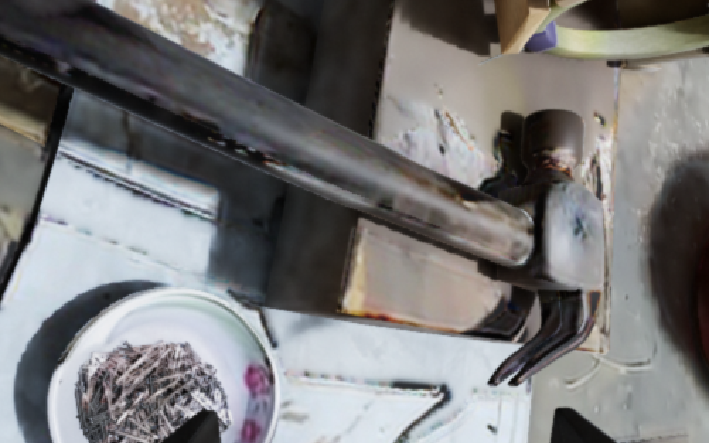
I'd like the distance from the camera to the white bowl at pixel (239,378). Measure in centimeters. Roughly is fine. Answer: Somewhere near 31 centimeters.
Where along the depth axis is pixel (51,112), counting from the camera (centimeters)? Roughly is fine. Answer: It's about 29 centimeters away.
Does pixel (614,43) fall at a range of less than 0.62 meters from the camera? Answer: yes
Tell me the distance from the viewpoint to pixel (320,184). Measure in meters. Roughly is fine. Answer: I'd estimate 0.23 meters.
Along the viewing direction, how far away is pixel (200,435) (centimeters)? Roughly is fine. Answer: The camera is 10 centimeters from pixel (200,435).
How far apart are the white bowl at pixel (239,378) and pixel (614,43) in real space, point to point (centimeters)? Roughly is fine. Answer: Approximately 28 centimeters.
